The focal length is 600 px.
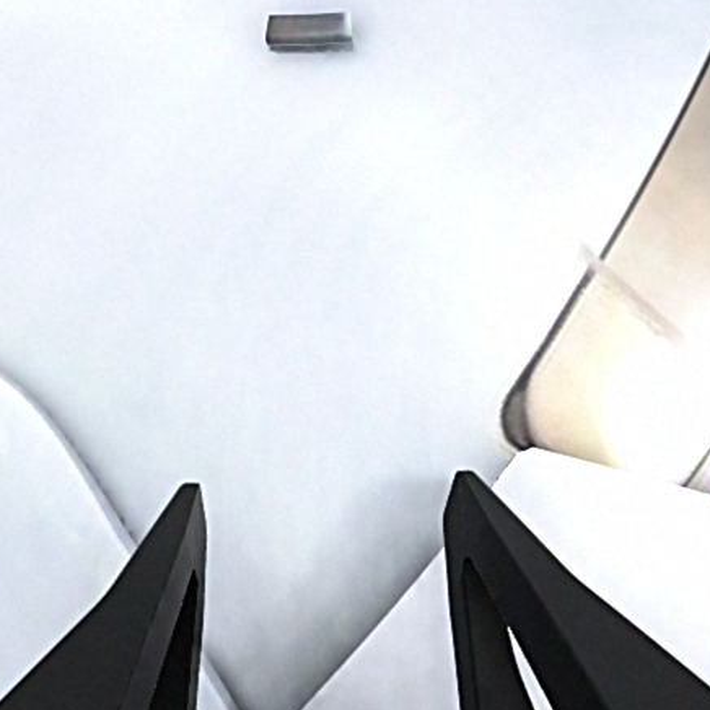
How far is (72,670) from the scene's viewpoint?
5.2cm

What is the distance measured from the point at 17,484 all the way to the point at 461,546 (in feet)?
0.443

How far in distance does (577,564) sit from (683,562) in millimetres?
34

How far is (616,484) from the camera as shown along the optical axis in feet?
0.471

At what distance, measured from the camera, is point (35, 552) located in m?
0.156

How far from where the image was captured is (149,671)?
0.197 feet

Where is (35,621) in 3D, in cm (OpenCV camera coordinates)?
(-10.0, 8.3, 15.6)

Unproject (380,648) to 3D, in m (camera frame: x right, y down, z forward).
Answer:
(0.008, 0.076, 0.144)

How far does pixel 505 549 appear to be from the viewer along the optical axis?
0.077 metres

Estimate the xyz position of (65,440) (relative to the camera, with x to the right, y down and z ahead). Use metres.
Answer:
(-0.087, 0.025, 0.165)

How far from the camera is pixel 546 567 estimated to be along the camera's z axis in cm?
7.3

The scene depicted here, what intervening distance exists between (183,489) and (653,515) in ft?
0.398

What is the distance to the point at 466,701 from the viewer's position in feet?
0.287

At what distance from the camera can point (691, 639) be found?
0.142 meters

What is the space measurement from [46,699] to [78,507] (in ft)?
0.395

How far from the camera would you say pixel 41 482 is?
0.516 ft
